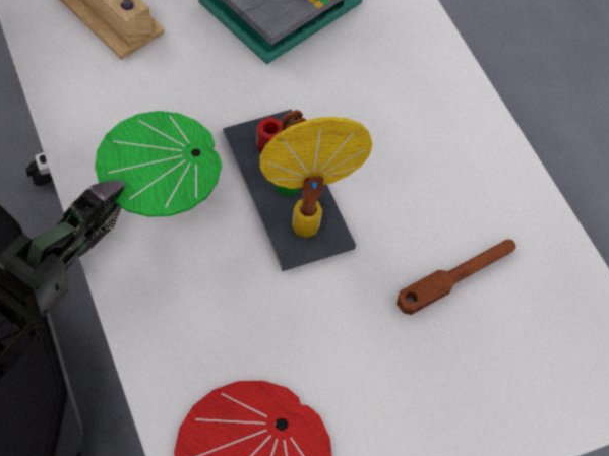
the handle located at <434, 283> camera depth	116.7 cm
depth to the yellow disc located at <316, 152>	106.8 cm
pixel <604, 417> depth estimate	111.5 cm
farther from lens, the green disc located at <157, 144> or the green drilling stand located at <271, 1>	the green drilling stand
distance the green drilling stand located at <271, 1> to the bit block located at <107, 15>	22.7 cm
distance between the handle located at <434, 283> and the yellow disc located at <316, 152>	22.7 cm
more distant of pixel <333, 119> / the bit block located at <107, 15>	the bit block located at <107, 15>
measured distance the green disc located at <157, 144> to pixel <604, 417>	59.9 cm
